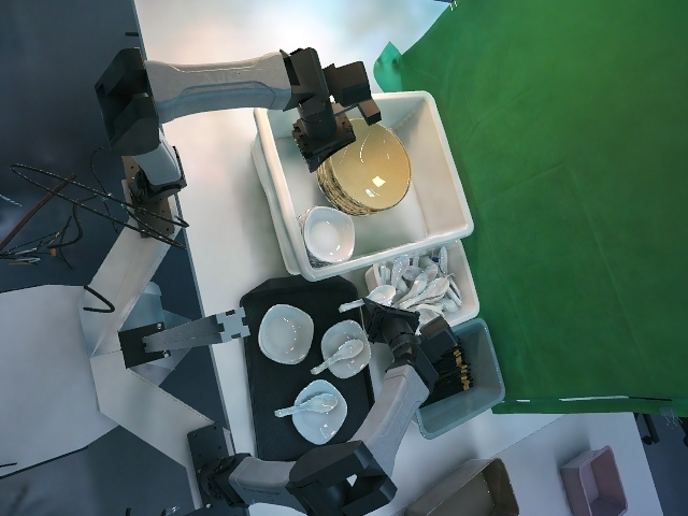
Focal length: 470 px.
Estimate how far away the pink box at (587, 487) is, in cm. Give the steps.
Actual size ≈ 18.9 cm
Edges: (565, 494), (621, 478)
Apparent size = √((621 - 565)² + (494 - 478)²) = 58 px
Depth = focal length × actual size / apparent size = 470 × 18.9 / 58 = 153.2 cm
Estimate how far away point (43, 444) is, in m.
0.83
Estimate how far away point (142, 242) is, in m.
0.97
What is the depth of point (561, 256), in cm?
107.2
